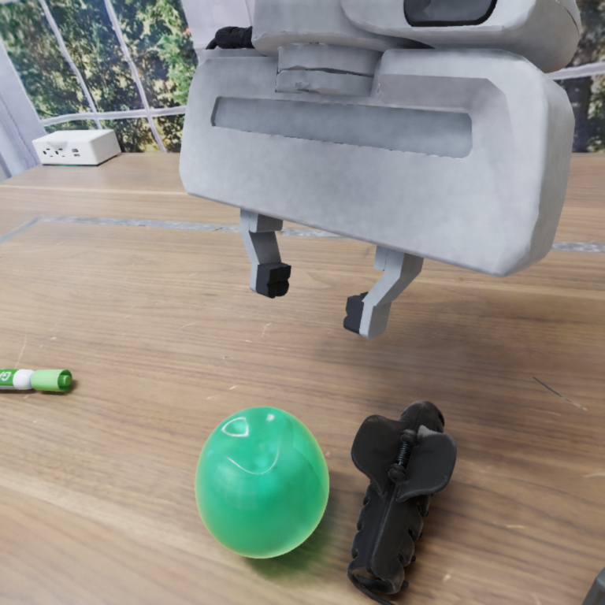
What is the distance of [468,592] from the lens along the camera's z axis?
220 mm

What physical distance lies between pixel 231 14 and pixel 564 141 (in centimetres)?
65.4

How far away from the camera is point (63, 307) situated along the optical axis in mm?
468

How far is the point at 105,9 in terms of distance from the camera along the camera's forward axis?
0.730 metres

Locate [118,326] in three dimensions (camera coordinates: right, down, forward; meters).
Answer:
(-0.170, 0.022, 0.430)

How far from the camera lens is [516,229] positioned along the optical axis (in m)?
0.158

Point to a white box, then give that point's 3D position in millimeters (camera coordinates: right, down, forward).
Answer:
(56, 154), at (-456, -275, 860)

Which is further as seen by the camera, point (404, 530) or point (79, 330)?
point (79, 330)

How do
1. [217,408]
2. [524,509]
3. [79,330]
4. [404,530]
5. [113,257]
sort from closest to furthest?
[404,530], [524,509], [217,408], [79,330], [113,257]

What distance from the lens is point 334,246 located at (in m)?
0.504

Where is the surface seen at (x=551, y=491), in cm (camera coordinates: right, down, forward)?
(13.7, 10.4, 25.5)

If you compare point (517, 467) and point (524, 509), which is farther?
point (517, 467)

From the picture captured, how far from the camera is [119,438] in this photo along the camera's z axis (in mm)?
321

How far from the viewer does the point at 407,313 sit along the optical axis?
396 millimetres

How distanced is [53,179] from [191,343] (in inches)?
23.52

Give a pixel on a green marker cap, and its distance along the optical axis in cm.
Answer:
(57,380), 35.6 cm

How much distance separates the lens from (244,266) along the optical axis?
492 millimetres

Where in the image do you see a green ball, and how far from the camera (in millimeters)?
(246, 500), 201 millimeters

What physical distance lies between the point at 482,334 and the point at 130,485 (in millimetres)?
274

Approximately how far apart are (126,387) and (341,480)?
18.7 cm
